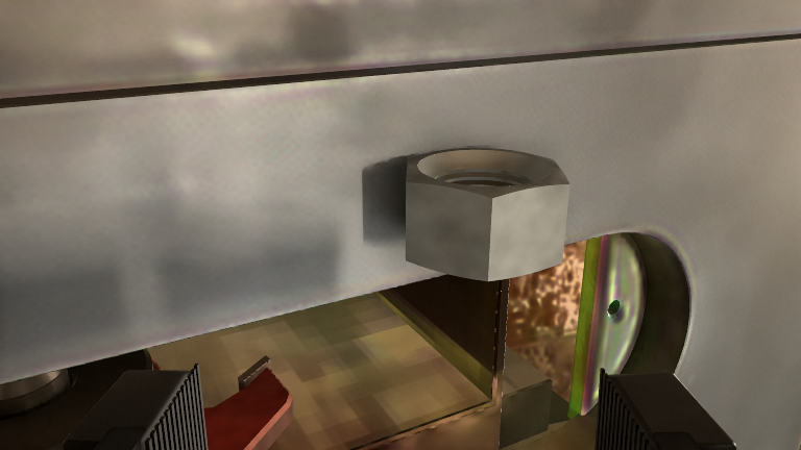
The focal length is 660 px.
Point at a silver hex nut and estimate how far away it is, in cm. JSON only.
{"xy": [490, 214], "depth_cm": 12.5}
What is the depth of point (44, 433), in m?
0.158
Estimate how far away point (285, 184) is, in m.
0.139
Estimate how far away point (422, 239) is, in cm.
13.5
